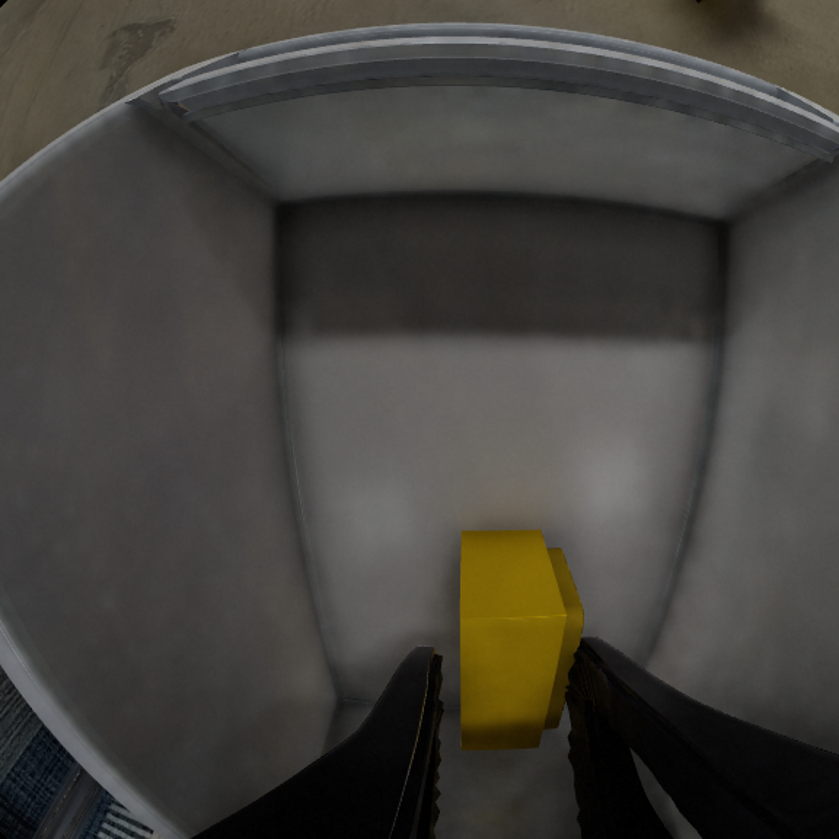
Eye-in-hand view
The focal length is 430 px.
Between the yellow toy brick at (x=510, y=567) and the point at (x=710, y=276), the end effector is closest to the yellow toy brick at (x=510, y=567).
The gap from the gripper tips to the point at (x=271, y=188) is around eleven centimetres.
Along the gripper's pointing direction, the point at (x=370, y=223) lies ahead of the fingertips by two centimetres.
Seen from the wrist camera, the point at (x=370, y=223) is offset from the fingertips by three centimetres to the left.
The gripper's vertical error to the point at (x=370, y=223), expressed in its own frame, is nine centimetres up.
